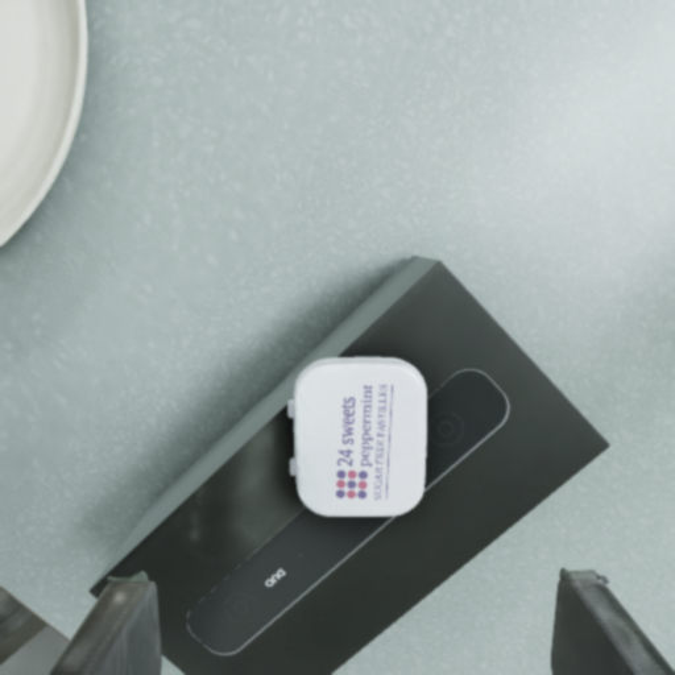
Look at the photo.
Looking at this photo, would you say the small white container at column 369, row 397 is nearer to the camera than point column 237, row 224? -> yes
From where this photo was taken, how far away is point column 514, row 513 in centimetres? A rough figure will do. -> 20
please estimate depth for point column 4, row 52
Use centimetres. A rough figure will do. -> 24
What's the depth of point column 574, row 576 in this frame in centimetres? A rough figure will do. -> 9
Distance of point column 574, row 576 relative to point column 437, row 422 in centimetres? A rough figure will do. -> 11
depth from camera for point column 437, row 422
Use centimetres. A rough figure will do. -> 20
